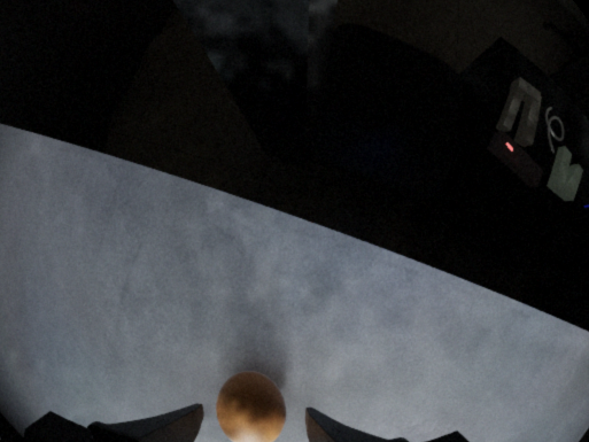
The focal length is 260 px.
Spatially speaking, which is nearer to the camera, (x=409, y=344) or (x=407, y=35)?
(x=409, y=344)

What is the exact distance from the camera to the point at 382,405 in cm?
15.1

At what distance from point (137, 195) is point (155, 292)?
0.067 m

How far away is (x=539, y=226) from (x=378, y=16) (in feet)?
3.407

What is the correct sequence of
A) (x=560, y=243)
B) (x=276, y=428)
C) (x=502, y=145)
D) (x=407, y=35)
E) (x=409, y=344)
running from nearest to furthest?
(x=276, y=428), (x=409, y=344), (x=502, y=145), (x=560, y=243), (x=407, y=35)

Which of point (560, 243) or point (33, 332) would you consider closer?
point (33, 332)

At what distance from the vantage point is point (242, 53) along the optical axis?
26.8 cm

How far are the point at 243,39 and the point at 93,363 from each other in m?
0.361

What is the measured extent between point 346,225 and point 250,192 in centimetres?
35.4

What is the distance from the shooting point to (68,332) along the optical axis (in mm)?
156

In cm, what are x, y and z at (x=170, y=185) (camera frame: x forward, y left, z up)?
(15.1, 7.8, 2.3)

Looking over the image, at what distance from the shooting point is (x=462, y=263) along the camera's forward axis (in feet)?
2.919

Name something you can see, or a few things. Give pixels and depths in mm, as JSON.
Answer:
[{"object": "v-shaped block", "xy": [563, 187], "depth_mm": 433}, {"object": "brown egg", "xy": [256, 401], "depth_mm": 116}, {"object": "long rectangular block", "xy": [524, 169], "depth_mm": 436}, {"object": "u-shaped block", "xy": [506, 116], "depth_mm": 435}]

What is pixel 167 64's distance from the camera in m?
0.897

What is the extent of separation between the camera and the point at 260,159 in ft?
2.947

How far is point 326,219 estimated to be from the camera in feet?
2.945

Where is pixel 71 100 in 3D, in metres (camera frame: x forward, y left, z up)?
(0.637, 0.816, 0.466)

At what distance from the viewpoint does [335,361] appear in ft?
0.495
